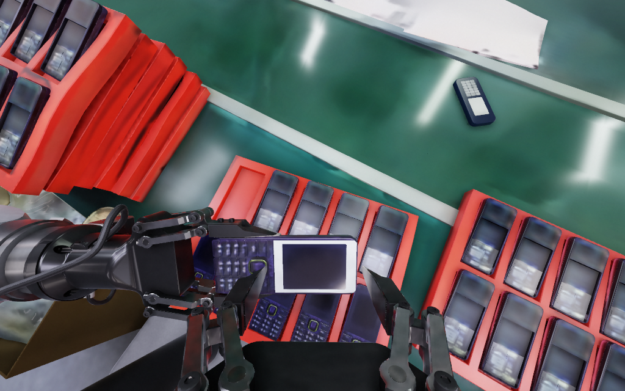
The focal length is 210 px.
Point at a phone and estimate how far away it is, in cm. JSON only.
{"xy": [470, 90], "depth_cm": 47.1}
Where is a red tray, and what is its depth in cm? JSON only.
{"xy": [57, 120], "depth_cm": 29.5}
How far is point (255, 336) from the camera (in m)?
0.334
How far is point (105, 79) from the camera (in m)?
0.321
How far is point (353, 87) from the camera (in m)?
0.506
